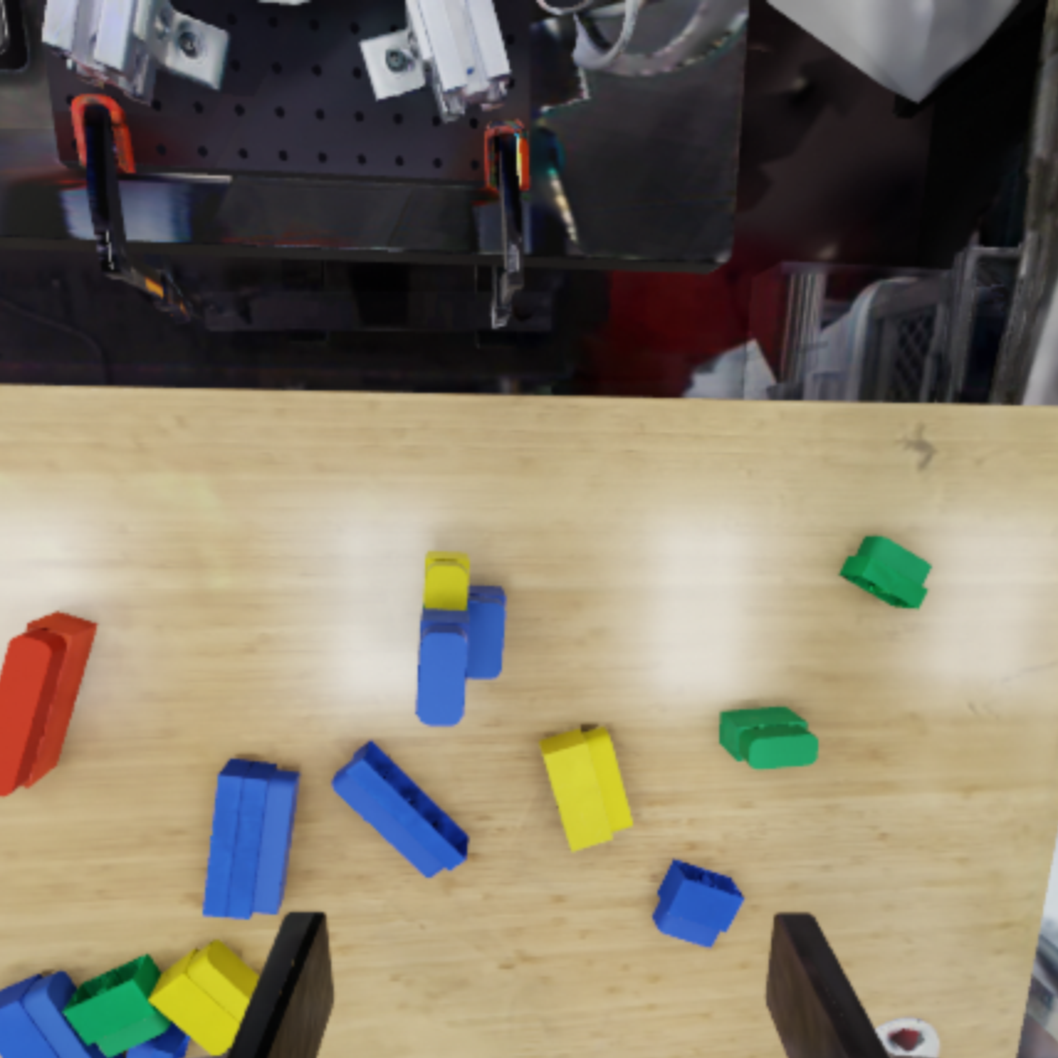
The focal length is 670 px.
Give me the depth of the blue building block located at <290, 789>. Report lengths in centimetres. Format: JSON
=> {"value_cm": 54.3}
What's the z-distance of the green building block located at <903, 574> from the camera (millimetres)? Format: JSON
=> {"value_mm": 569}
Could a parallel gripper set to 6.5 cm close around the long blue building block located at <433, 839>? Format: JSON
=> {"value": true}
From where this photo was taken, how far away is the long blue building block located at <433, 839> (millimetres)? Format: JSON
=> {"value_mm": 562}
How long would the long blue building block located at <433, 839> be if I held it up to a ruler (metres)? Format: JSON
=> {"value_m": 0.130}
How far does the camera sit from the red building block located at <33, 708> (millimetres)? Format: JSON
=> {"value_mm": 478}
